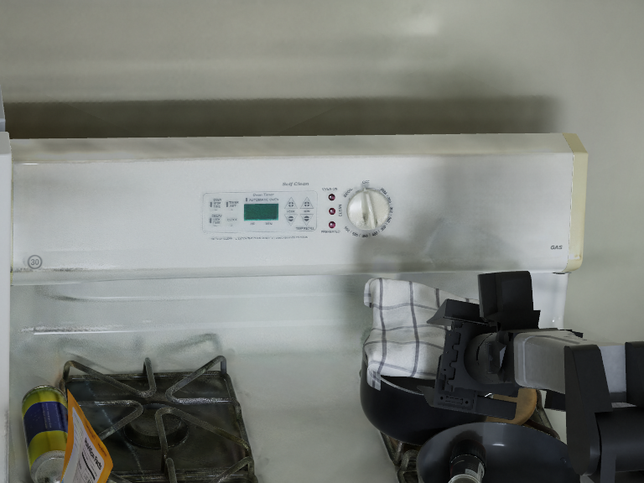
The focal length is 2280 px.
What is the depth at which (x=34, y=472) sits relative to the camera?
264.0 cm

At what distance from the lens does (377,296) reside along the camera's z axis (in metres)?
2.730

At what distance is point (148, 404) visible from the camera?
2.830 metres

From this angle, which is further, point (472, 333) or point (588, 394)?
point (472, 333)

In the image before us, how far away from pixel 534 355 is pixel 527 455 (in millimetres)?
399

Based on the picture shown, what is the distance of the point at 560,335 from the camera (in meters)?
2.342

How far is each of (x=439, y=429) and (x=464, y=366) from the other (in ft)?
0.520

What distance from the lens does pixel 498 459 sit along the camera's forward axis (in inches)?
107.17

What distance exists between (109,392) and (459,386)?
521 millimetres

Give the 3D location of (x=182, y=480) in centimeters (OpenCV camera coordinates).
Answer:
(-16.6, 28.3, 270.5)

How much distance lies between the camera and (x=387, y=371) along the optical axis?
2.662 m

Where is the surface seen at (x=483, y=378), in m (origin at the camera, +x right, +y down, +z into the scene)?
(0.180, 0.153, 2.537)

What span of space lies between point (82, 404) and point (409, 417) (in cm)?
39.9

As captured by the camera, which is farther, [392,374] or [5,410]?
[392,374]

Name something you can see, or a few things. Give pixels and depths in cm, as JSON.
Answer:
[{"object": "grate", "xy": [64, 380], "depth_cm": 286.1}, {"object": "oven knob", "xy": [371, 208], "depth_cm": 286.7}]

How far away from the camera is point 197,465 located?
2758 mm

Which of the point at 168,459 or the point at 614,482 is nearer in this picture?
the point at 614,482

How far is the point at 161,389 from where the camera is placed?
2.887 metres
